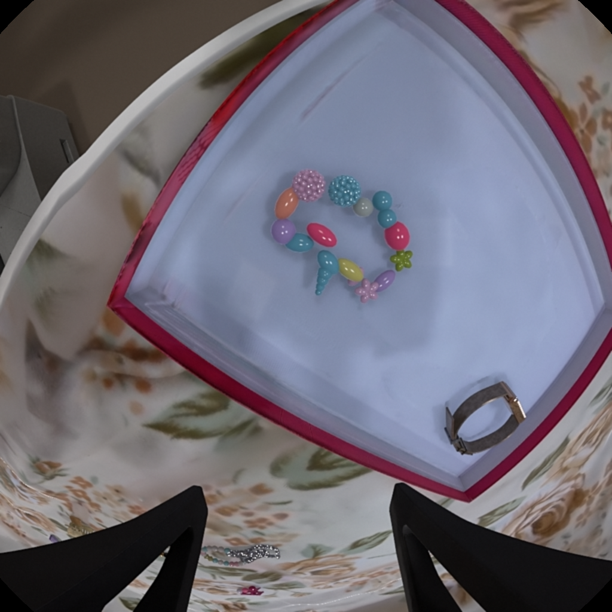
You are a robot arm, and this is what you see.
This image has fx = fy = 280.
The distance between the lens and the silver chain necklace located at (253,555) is 20.9 centimeters.
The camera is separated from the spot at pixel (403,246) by 11.6 centimeters.
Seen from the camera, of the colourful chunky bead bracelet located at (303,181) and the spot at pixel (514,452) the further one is the spot at pixel (514,452).
